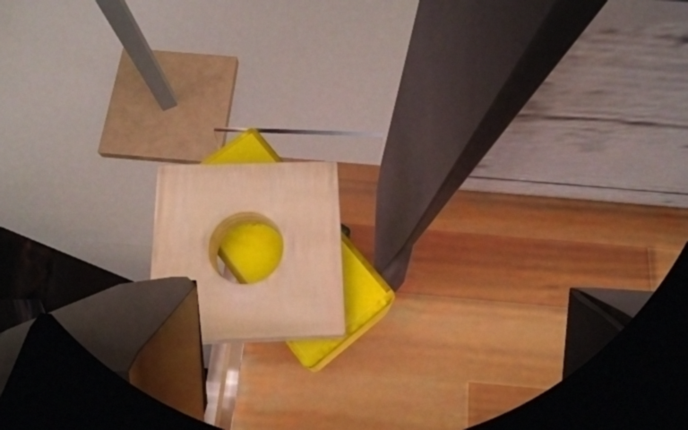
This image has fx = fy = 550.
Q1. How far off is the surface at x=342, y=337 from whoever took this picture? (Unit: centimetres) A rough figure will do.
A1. It's 13 centimetres away.

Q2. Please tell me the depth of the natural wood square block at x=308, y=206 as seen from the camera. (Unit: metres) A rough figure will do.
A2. 0.13 metres from the camera.

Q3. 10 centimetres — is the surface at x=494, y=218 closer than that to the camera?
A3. nope

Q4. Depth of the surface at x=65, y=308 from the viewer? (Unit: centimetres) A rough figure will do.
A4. 6 centimetres from the camera.

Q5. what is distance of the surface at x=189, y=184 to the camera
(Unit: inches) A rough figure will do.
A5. I'd estimate 5 inches.

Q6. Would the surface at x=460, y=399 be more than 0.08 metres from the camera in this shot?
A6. yep

